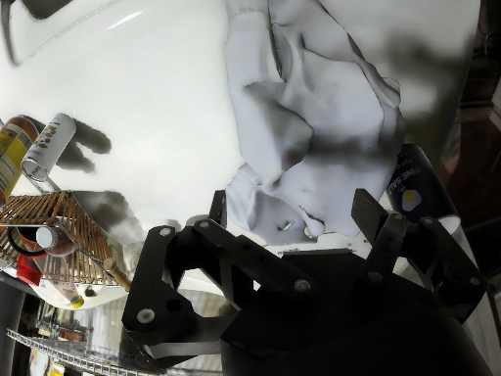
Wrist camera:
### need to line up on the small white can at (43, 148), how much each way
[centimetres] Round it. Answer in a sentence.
To point right at the small white can at (43, 148), I need to shift 27 cm left and 2 cm up.

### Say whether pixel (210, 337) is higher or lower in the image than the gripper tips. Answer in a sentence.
Pixel (210, 337) is lower in the image.

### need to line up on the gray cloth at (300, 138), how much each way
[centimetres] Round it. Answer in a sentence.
To point right at the gray cloth at (300, 138), I need to shift 2 cm right and 2 cm up.

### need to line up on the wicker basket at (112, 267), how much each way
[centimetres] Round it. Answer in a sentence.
To point right at the wicker basket at (112, 267), I need to shift 23 cm left and 17 cm down.

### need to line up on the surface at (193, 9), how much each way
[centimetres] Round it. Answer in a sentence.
To point right at the surface at (193, 9), I need to shift 8 cm left and 15 cm up.

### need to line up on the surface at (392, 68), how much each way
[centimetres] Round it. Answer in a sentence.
To point right at the surface at (392, 68), I need to shift 14 cm right and 10 cm up.

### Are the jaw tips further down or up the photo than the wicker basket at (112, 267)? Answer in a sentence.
In the photo, the jaw tips appear further up.

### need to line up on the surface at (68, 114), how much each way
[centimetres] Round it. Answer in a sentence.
To point right at the surface at (68, 114), I need to shift 26 cm left and 5 cm up.

